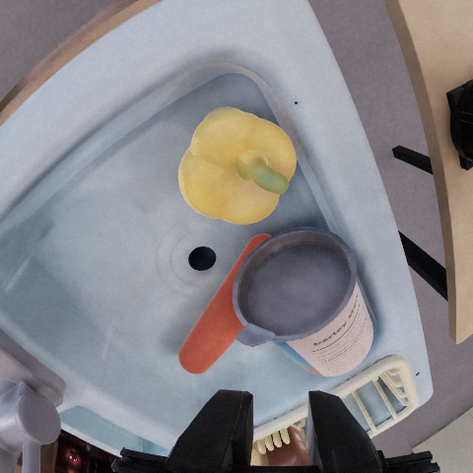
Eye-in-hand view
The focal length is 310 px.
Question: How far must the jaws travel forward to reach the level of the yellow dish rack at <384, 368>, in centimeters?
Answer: approx. 9 cm

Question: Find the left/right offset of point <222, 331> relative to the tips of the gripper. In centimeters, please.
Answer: left 4 cm

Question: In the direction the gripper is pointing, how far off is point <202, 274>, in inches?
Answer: approx. 3 in

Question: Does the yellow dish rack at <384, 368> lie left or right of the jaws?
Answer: right

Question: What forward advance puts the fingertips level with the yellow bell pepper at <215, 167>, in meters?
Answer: approx. 0.01 m

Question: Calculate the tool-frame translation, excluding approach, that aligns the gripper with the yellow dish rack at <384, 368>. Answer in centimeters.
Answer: right 7 cm and down 3 cm

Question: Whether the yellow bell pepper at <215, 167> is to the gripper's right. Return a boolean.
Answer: false

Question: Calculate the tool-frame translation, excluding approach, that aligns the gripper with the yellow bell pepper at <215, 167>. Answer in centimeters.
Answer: left 3 cm and up 10 cm

